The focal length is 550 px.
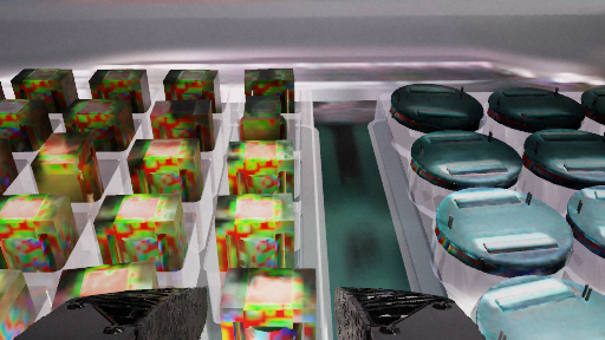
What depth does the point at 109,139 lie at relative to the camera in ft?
1.021

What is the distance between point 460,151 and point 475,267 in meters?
0.092

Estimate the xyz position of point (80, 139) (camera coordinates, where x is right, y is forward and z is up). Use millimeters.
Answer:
(-112, 277, 15)

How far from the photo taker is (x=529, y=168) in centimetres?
31.2

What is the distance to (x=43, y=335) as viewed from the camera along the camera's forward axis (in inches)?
4.56

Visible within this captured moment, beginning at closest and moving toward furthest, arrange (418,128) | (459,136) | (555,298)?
(555,298) < (459,136) < (418,128)

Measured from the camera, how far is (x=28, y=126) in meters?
0.307

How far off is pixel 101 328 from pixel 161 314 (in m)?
0.019

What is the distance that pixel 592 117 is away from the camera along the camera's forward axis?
365mm

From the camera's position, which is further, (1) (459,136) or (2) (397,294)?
(1) (459,136)

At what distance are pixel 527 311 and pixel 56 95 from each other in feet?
0.984

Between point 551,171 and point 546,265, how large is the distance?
83mm

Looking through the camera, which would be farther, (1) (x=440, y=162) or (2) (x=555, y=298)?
(1) (x=440, y=162)

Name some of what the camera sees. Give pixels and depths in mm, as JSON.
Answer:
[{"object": "teal coil", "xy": [486, 222], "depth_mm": 257}]

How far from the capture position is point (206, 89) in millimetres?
346

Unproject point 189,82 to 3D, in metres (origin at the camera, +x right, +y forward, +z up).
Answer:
(-0.071, 0.344, 0.055)

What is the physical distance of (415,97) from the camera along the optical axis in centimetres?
37.1

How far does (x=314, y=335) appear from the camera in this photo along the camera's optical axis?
0.187m
